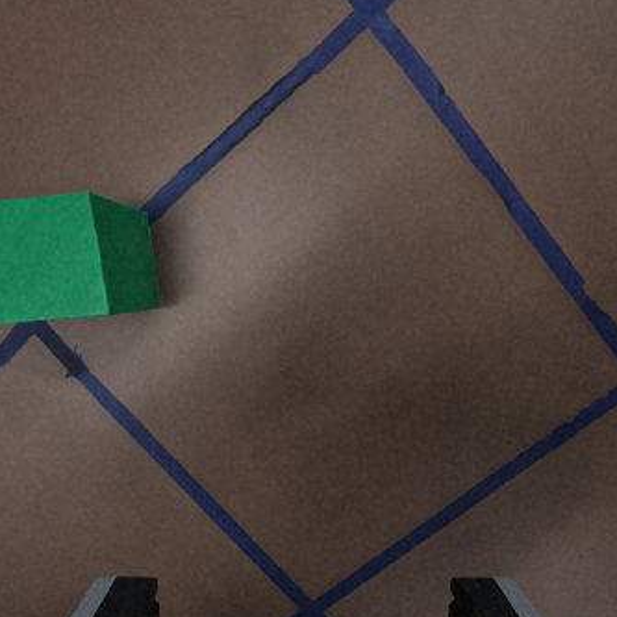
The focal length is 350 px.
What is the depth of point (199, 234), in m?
0.19
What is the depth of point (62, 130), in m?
0.18
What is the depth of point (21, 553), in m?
0.22
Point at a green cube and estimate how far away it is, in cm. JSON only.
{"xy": [60, 245], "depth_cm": 13.7}
